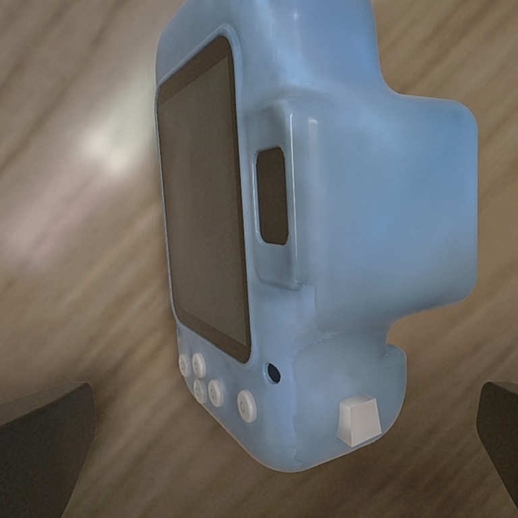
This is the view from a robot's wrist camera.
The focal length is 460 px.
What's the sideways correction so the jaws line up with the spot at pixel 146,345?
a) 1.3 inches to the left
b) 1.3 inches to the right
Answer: a
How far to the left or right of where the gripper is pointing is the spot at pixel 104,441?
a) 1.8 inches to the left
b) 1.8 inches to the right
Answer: a
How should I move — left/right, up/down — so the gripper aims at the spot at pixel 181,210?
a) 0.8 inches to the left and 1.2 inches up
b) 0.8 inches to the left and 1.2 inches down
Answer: a
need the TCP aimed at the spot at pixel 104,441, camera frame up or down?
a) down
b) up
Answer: a
